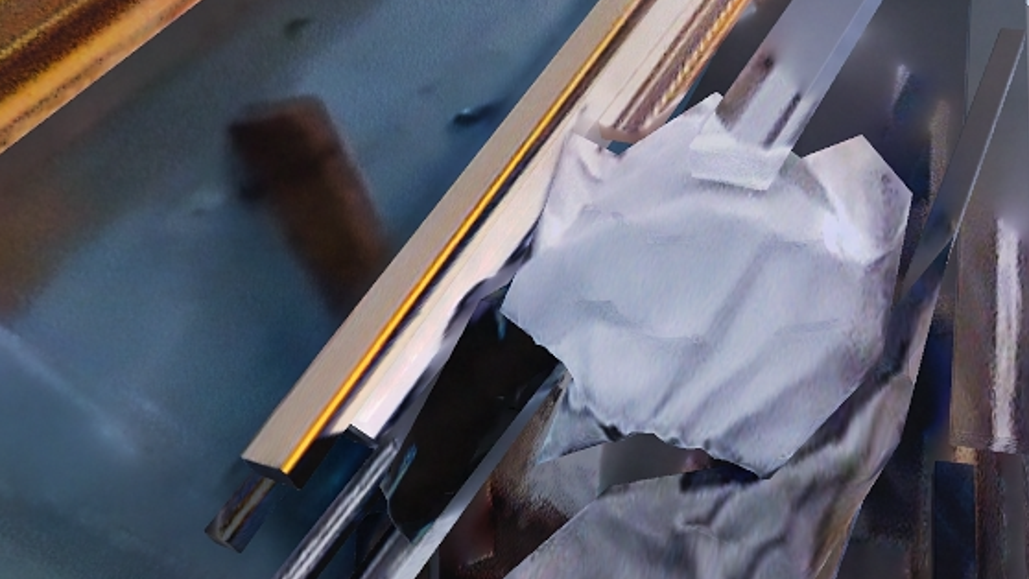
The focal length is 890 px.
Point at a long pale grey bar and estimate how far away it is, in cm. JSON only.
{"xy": [734, 148], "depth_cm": 64.0}
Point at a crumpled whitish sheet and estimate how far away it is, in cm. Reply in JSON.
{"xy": [745, 369], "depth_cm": 53.5}
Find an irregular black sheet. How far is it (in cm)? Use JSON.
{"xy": [484, 395], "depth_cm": 63.9}
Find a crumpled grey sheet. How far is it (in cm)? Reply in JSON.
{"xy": [679, 568], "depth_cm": 50.2}
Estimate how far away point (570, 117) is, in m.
0.833
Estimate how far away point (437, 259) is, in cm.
70.2
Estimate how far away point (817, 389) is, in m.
0.516
